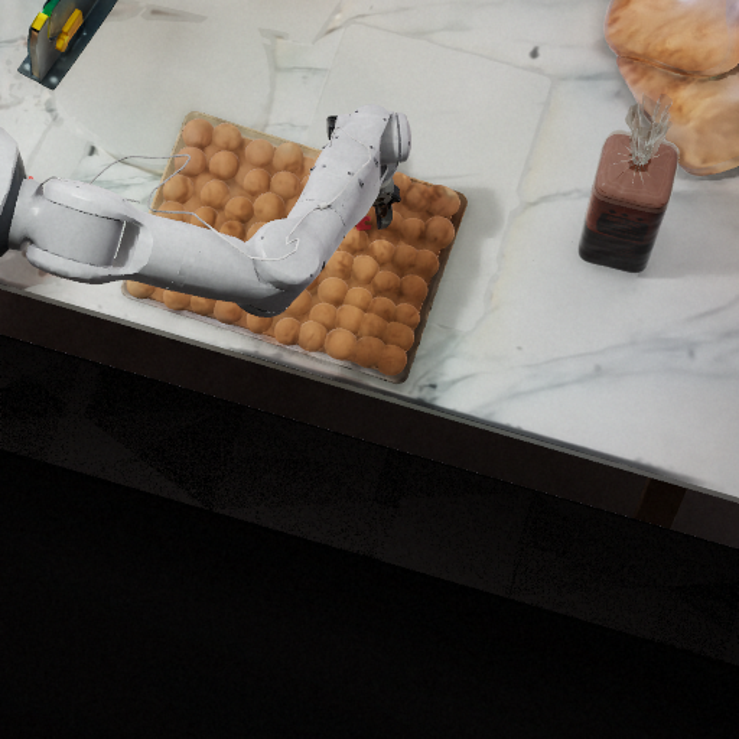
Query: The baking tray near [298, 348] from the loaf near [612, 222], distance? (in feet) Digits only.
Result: 1.7
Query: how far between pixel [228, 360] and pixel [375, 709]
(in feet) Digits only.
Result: 7.8
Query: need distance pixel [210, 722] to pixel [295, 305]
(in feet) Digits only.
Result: 4.8
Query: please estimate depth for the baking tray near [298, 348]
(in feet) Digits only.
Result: 14.3
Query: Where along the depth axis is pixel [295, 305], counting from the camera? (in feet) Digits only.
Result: 14.4
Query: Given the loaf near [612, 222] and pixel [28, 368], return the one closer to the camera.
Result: pixel [28, 368]
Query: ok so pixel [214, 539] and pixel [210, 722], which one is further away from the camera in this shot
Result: pixel [210, 722]
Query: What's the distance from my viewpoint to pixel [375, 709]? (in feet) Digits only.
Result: 9.1
